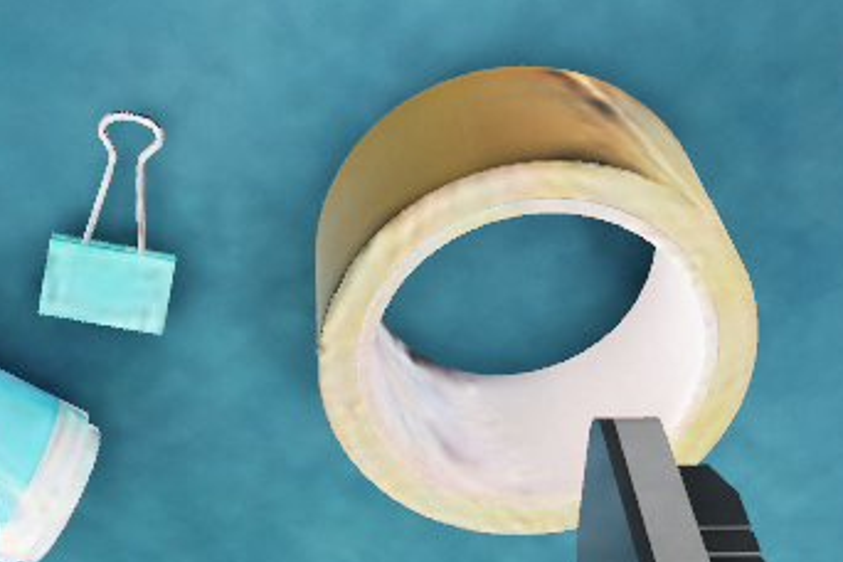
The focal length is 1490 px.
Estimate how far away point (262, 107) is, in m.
0.364
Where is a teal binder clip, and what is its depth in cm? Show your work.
Pixel: (112, 284)
Edge pixels: (100, 322), (135, 113)
Size in pixels = sqrt((135 - 100)**2 + (322 - 113)**2) = 212 px
Actual size ~ 5.4 cm
Depth = focal length * actual size / size in pixels = 1490 * 5.4 / 212 = 38.0 cm
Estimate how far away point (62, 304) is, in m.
0.379
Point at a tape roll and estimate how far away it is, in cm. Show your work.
Pixel: (442, 161)
Edge pixels: (323, 400), (709, 199)
Size in pixels = sqrt((709 - 323)**2 + (400 - 199)**2) = 435 px
Actual size ~ 9.7 cm
Depth = focal length * actual size / size in pixels = 1490 * 9.7 / 435 = 33.2 cm
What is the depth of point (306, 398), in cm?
41.2
